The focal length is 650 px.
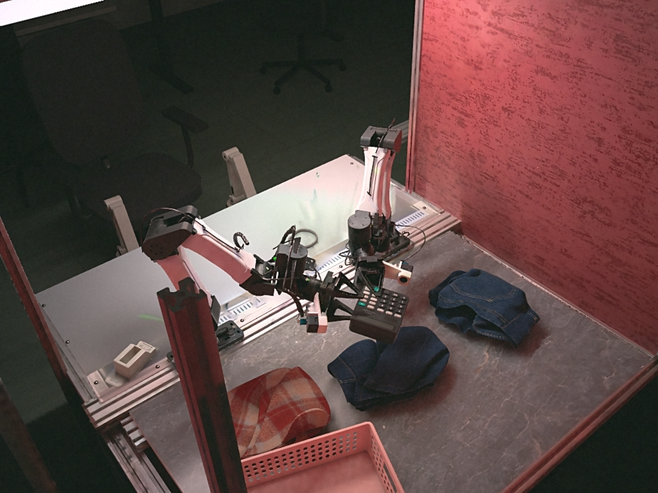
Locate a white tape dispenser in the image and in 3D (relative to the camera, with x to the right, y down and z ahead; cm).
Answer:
[139, 352], at (-48.5, 27.2, 166.8)

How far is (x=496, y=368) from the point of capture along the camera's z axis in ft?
5.387

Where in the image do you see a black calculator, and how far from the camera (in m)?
(378, 317), 1.517 m

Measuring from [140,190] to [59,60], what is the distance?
61.4 centimetres

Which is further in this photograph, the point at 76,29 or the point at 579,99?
the point at 76,29

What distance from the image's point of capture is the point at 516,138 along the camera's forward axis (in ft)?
5.852

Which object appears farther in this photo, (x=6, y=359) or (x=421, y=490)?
(x=6, y=359)

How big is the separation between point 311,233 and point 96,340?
0.727 metres

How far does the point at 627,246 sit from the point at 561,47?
1.713 feet

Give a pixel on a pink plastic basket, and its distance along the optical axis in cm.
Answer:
(340, 469), 143.6 cm

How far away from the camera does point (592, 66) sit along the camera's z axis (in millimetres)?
1509

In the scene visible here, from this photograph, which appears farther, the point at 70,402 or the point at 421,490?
the point at 70,402

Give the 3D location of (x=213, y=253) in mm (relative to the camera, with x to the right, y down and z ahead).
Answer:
(-265, 17, 1485)

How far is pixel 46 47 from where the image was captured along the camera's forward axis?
2.605 m

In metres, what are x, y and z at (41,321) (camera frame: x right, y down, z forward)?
(-0.691, 0.180, 1.564)

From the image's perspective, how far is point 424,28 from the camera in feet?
6.224

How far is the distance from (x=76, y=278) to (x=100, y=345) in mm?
312

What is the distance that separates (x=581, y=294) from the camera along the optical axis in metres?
1.836

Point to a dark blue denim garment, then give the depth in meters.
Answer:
(391, 382), 1.557 meters

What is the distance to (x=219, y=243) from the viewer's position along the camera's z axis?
1.484 metres

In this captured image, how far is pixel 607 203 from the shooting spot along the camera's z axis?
5.360 ft
